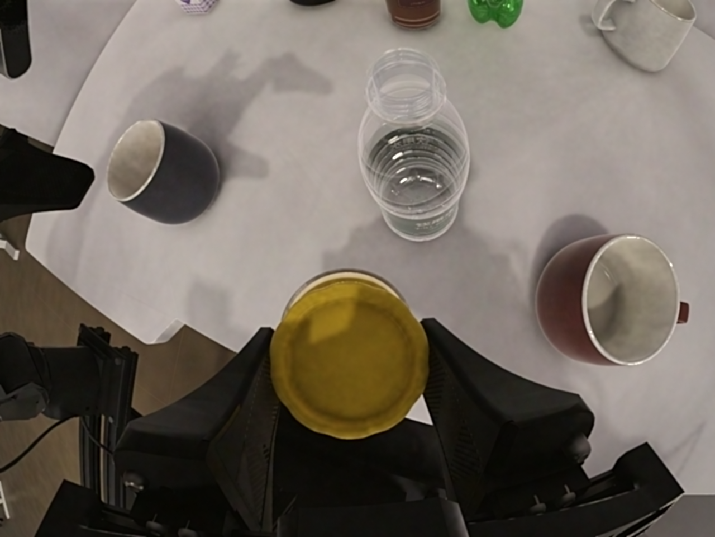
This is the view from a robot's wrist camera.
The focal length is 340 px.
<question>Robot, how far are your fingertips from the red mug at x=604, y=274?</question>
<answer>9.3 in</answer>
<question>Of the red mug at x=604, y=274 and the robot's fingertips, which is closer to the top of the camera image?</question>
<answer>the red mug at x=604, y=274</answer>
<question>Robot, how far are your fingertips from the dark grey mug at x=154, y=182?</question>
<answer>8.6 in</answer>
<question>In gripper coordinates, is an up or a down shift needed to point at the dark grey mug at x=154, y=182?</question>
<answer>up</answer>
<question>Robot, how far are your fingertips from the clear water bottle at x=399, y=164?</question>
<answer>3.0 in</answer>
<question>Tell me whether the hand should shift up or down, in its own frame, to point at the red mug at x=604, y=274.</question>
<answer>down</answer>
